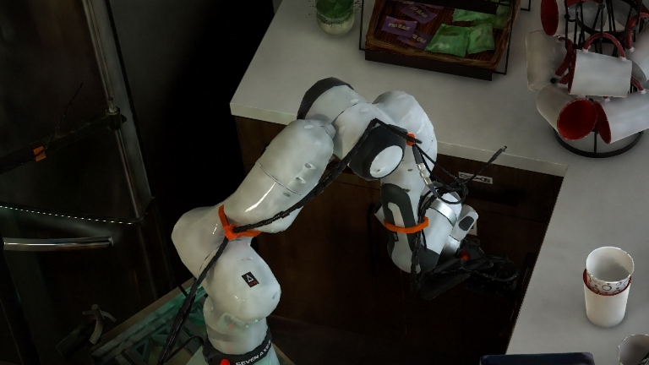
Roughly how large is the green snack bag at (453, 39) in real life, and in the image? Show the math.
True size ≈ 7.5 cm
Edge pixels: (433, 36), (467, 42)
Size in pixels = √((467 - 433)² + (42 - 36)²) = 35 px
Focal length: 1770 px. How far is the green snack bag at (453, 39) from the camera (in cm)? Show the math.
Depth = focal length · true size / size in pixels = 1770 · 7.5 / 35 = 379.3 cm
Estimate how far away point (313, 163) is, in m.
2.999
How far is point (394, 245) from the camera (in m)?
3.333
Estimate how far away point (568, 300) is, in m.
3.385
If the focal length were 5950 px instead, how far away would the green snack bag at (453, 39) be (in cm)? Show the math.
Depth = focal length · true size / size in pixels = 5950 · 7.5 / 35 = 1275.0 cm
